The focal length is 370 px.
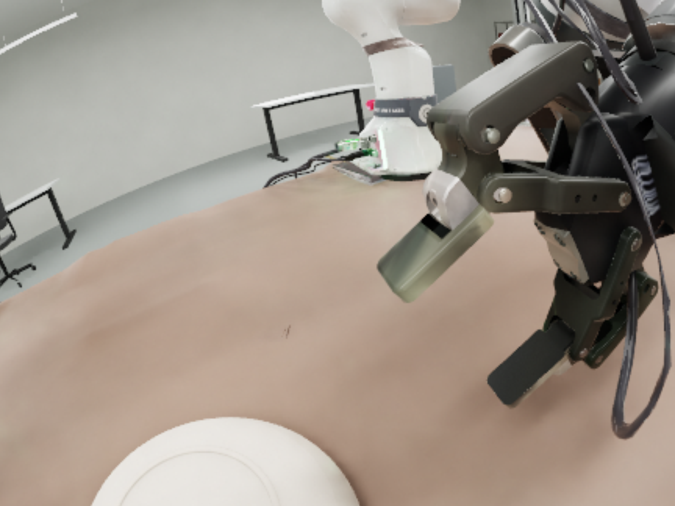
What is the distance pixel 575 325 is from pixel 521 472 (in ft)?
0.35

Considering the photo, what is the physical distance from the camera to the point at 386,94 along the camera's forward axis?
62.7cm

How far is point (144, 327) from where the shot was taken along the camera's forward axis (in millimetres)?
396

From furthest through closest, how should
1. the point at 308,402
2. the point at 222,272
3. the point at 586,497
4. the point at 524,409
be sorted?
the point at 222,272 → the point at 308,402 → the point at 524,409 → the point at 586,497

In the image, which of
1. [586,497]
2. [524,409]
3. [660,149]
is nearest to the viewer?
[660,149]

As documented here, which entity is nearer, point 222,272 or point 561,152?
point 561,152

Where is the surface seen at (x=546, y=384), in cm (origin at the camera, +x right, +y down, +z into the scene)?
(15.5, 9.5, 23.4)

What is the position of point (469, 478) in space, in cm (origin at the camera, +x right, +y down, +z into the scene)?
(8.0, 13.4, 18.6)

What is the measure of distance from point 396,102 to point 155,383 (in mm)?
568

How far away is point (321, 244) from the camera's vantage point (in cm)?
50.0

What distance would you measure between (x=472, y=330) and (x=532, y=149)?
0.69m

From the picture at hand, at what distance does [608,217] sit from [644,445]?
0.18 metres

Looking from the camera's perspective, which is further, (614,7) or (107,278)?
(107,278)

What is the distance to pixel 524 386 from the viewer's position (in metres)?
0.15

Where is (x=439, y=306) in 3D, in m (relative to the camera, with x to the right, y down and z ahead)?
(0.097, 0.050, 0.340)

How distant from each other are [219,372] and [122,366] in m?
0.13

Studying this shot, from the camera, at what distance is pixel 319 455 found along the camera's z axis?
0.20 meters

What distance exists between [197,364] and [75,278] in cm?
44.7

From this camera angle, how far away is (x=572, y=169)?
0.11 metres

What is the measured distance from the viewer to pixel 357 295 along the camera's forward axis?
379mm

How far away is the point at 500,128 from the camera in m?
0.09

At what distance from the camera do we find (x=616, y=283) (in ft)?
0.41
